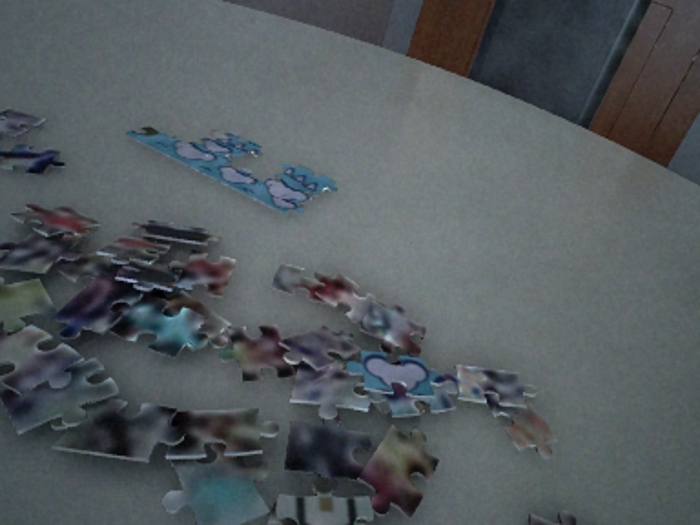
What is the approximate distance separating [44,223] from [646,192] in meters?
0.359

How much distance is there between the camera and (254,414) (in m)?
0.140

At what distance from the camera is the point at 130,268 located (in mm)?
170

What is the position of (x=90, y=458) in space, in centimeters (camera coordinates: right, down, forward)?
(-5.4, 4.1, 12.6)

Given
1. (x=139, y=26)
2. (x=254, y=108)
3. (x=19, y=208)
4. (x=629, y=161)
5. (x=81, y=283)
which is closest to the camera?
(x=81, y=283)

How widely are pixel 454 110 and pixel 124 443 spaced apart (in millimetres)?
354

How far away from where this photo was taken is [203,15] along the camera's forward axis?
449 millimetres

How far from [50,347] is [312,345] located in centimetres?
6.5

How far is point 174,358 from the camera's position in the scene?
5.91 inches

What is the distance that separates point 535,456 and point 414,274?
0.083 metres

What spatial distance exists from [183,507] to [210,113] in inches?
8.55

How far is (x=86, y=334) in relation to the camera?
0.154 metres

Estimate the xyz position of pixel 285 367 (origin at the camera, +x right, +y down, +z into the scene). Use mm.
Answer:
(-17, 28, 158)

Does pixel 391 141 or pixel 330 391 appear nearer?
pixel 330 391

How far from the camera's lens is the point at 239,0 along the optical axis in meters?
1.204

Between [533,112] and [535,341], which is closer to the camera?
[535,341]

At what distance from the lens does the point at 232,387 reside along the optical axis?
151 mm

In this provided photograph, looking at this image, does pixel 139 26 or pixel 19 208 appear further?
pixel 139 26

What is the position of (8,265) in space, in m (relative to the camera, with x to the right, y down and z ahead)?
(-0.092, 0.001, 0.162)

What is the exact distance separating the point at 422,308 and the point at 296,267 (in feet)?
0.151

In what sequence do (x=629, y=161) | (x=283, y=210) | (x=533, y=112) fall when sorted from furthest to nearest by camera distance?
(x=533, y=112) > (x=629, y=161) > (x=283, y=210)

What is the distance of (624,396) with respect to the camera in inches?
7.40

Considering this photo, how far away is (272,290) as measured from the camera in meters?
0.188
